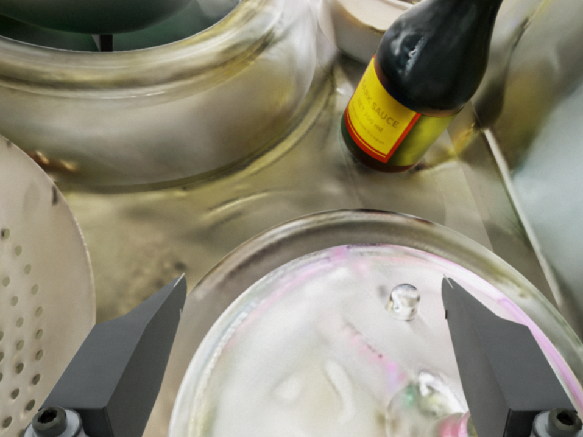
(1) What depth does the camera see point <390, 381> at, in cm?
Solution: 27.2
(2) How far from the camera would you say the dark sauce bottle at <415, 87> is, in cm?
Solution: 38.6
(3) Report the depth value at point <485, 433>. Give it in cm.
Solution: 10.4
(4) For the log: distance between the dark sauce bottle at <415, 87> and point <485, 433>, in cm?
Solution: 32.3
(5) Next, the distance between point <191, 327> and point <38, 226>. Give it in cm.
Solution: 9.5
